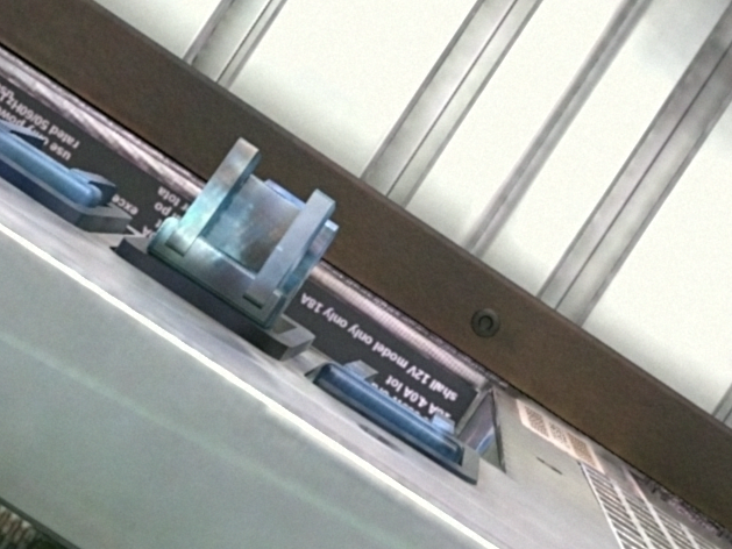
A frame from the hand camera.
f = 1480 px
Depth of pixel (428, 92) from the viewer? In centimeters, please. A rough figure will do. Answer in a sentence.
Pixel (428, 92) is at a depth of 29 centimeters.

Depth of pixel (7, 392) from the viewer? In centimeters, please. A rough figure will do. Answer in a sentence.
Pixel (7, 392) is at a depth of 11 centimeters.

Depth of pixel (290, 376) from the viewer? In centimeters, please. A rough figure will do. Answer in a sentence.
Pixel (290, 376) is at a depth of 12 centimeters.

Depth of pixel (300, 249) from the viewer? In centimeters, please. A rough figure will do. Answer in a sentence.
Pixel (300, 249) is at a depth of 13 centimeters.

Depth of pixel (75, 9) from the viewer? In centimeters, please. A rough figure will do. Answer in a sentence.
Pixel (75, 9) is at a depth of 26 centimeters.

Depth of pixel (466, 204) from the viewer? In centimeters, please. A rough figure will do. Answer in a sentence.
Pixel (466, 204) is at a depth of 28 centimeters.

